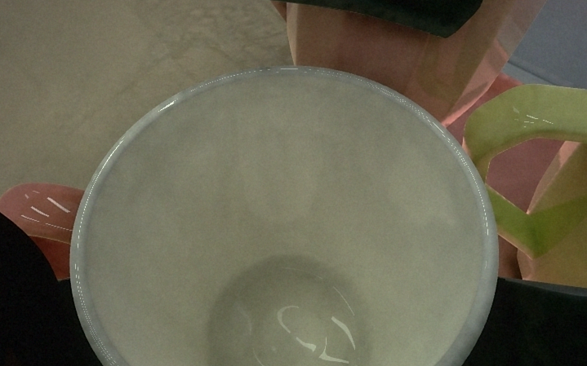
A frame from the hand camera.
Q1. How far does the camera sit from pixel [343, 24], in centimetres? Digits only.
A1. 12.7

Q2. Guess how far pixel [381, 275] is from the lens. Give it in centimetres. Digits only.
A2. 15.0

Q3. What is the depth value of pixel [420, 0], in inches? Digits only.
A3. 4.1

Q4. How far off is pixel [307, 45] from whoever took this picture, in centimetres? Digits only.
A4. 14.5

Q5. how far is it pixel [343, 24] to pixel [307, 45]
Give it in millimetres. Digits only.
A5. 21

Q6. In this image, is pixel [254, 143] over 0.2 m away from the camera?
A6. No.

